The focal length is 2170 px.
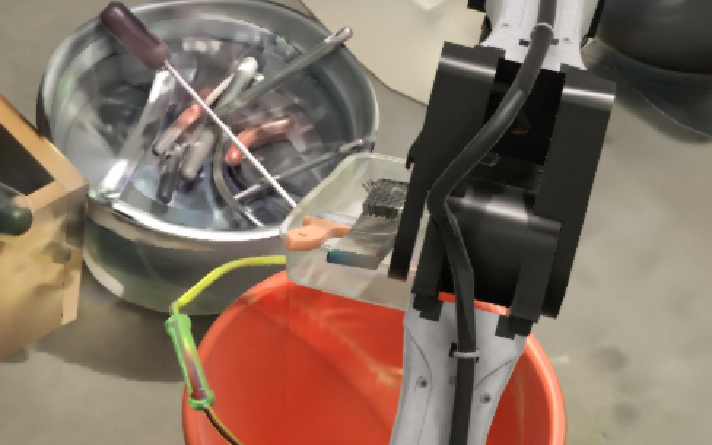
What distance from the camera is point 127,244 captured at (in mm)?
1893

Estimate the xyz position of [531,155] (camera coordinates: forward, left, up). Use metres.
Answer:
(1.134, -0.092, 0.035)

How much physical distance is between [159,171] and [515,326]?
908mm

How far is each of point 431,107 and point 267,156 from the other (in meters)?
0.905

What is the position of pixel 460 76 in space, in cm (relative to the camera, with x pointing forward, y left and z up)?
(109.0, -5.2, 7.3)

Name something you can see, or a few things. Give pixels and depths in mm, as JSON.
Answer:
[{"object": "wire brush", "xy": [378, 232], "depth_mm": 1427}, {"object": "screwdriver", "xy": [152, 53], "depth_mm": 1971}, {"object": "silver metal bar", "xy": [145, 124], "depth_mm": 1930}, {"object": "dark grey rod", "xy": [277, 78], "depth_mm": 1981}, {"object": "curved red tool handle", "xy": [247, 139], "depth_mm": 1971}, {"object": "orange handled paint brush", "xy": [317, 234], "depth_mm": 1395}]

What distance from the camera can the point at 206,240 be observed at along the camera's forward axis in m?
1.832

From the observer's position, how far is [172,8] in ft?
6.637

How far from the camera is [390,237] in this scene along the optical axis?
141.7 cm

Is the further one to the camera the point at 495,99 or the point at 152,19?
the point at 152,19

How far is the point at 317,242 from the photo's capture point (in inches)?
54.16

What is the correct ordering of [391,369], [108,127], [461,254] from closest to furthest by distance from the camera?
1. [461,254]
2. [391,369]
3. [108,127]

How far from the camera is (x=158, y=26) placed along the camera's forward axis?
79.92 inches

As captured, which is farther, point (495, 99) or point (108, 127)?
point (108, 127)

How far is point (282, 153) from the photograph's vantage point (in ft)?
6.543

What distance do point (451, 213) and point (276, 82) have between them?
92.2cm

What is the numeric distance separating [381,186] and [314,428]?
0.392m

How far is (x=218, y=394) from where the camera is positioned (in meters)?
1.740
